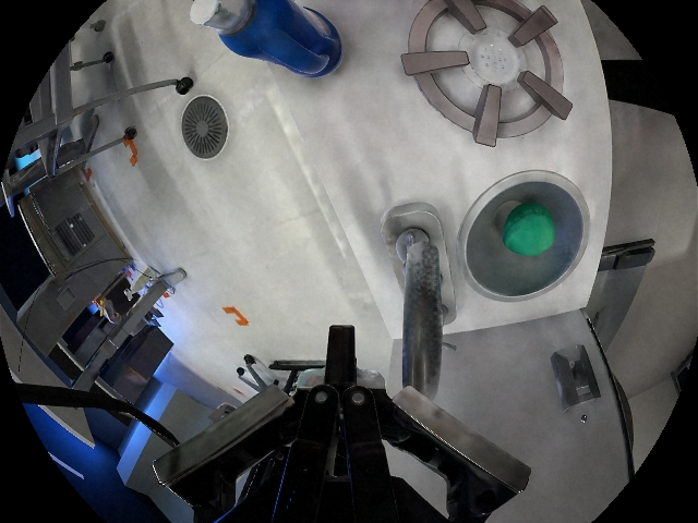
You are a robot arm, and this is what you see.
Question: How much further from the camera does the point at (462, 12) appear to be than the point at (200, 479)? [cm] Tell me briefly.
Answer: It's 4.6 cm farther away.

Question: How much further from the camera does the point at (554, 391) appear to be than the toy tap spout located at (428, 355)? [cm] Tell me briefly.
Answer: It's 7.8 cm farther away.

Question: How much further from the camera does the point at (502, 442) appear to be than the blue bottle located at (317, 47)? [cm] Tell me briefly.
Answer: It's 5.5 cm farther away.

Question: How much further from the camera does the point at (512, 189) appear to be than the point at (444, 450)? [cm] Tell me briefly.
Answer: It's 16.6 cm farther away.

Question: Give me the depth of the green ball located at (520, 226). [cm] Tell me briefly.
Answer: I'd estimate 21.3 cm.

